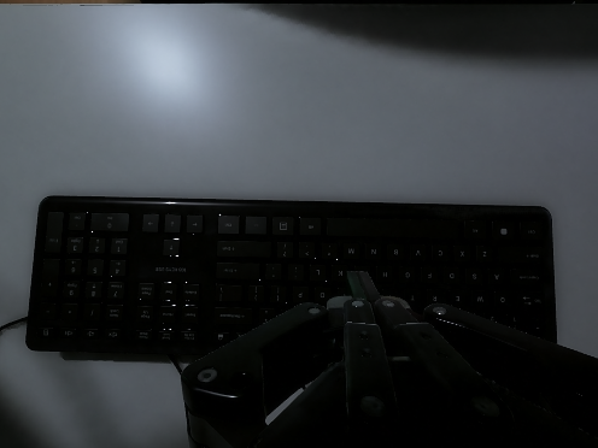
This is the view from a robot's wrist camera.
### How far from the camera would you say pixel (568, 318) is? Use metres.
0.279 metres

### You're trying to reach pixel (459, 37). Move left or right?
right

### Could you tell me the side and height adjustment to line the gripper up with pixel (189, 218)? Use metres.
left: 0.130 metres and up: 0.018 metres

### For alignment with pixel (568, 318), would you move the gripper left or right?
right

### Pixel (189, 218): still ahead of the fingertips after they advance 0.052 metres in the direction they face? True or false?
true

